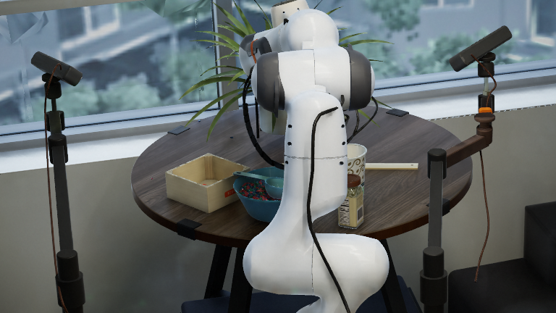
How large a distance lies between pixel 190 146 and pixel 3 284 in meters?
0.85

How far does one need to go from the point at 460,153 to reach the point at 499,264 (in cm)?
162.7

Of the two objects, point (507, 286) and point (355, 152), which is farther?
point (507, 286)

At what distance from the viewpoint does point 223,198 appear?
3.46 m

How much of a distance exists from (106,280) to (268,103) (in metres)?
1.65

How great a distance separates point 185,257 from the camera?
14.433 feet

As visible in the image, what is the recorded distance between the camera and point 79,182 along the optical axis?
424.9 cm

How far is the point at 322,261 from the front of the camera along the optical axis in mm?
2795

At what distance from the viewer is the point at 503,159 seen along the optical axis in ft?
14.66

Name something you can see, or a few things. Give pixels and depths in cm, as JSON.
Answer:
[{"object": "light wooden strip", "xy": [384, 167], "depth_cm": 360.4}, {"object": "wooden box", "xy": [184, 177], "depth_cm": 353.6}, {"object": "green plant", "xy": [216, 79], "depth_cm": 368.0}, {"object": "teal measuring scoop", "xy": [271, 188], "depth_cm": 337.5}]

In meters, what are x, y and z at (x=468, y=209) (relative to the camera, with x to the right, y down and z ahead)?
(0.530, 0.148, 4.511)

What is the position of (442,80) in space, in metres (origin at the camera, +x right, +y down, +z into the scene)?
(0.462, -0.212, 4.539)

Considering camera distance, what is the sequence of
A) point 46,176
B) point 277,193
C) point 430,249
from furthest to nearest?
point 46,176 → point 277,193 → point 430,249

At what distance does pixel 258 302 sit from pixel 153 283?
1.879 feet

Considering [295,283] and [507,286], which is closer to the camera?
[295,283]

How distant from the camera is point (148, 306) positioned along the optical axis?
14.556 ft

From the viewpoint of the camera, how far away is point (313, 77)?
2.84m

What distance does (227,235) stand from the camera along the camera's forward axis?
3335 millimetres
